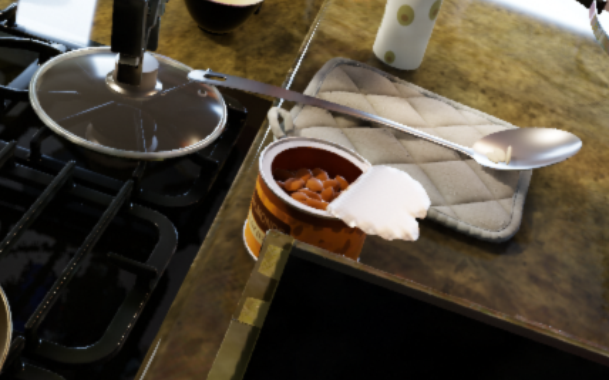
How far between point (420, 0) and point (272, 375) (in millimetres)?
461

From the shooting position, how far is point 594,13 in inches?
41.47

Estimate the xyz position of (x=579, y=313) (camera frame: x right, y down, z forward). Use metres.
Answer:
(0.205, 0.092, 0.627)

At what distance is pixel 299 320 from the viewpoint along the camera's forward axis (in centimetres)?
44.6

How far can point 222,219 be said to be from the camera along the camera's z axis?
2.009ft

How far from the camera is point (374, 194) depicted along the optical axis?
0.557 m

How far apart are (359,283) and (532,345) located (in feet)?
0.298

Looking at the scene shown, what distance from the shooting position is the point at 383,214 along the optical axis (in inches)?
21.30

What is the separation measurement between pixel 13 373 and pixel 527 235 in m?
0.407

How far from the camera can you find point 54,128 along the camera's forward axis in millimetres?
814

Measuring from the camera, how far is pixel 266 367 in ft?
1.547

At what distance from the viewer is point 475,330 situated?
42.2 cm

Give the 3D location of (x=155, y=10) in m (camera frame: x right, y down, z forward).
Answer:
(-0.136, -0.165, 0.795)

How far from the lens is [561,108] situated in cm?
88.4

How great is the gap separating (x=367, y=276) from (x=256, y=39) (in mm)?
816

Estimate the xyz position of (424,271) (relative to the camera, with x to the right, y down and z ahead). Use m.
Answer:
(0.088, 0.059, 0.621)
